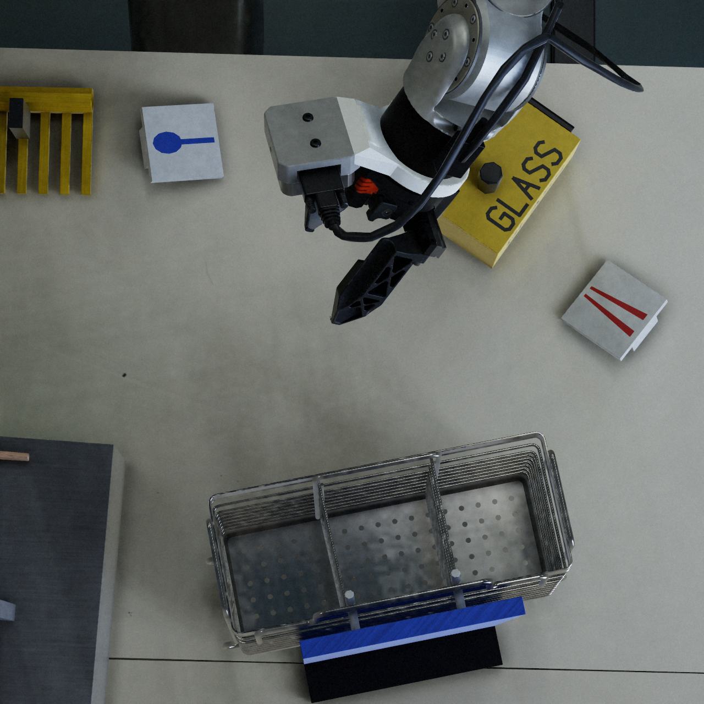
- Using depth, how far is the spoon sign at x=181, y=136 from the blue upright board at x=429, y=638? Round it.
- 0.4m
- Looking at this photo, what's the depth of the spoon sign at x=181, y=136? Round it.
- 1.5m
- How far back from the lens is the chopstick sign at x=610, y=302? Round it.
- 1.5m
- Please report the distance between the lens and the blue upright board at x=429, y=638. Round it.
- 1.5m
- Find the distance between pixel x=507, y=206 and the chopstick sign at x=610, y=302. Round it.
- 0.1m
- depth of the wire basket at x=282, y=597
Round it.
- 1.5m
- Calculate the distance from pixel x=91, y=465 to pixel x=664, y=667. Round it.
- 0.4m
